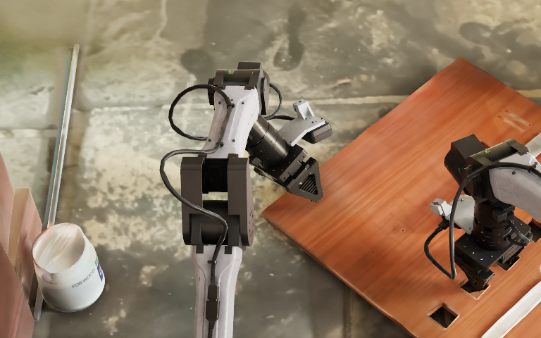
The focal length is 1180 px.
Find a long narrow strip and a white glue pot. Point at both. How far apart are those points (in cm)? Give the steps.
Long narrow strip: pixel (530, 304), depth ≈ 175.7 cm
White glue pot: pixel (70, 288), depth ≈ 181.4 cm
Gap in the image plane ≈ 69.8 cm
Depth gap = 181.4 - 175.7 = 5.7 cm
Straight-line distance = sqrt(gap in the image plane^2 + depth gap^2) = sqrt(69.8^2 + 5.7^2) = 70.0 cm
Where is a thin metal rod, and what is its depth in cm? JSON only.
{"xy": [53, 207], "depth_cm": 198.8}
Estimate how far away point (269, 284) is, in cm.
186.0
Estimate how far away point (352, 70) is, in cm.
214.5
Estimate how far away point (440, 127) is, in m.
2.005
